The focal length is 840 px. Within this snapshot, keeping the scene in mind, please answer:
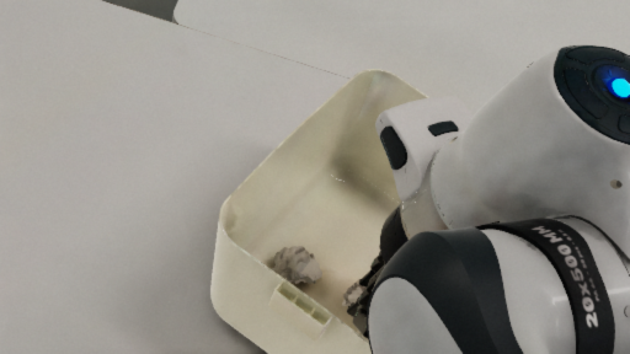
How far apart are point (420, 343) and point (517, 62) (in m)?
0.710

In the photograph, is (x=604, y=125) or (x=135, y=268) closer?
(x=604, y=125)

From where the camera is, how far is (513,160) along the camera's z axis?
445 millimetres

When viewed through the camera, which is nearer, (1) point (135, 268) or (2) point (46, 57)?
(1) point (135, 268)

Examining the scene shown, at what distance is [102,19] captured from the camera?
0.898m

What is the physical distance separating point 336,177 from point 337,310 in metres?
0.148

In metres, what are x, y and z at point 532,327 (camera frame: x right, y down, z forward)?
(0.097, 0.067, 0.376)

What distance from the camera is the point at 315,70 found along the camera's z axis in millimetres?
930

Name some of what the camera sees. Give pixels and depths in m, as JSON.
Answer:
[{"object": "crumpled white ball", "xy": [358, 289], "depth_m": 0.710}]

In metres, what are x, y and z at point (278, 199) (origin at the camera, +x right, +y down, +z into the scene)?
(-0.032, 0.020, 0.751)

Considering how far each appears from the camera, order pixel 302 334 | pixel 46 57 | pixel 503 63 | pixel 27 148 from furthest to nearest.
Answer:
pixel 503 63
pixel 46 57
pixel 27 148
pixel 302 334

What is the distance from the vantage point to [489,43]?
1041 mm

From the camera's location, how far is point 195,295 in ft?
2.378

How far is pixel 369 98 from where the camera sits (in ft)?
2.552

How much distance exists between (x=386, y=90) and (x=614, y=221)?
372 mm

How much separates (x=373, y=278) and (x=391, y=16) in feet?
1.525

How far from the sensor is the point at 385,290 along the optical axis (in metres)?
0.411

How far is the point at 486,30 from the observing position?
1056 mm
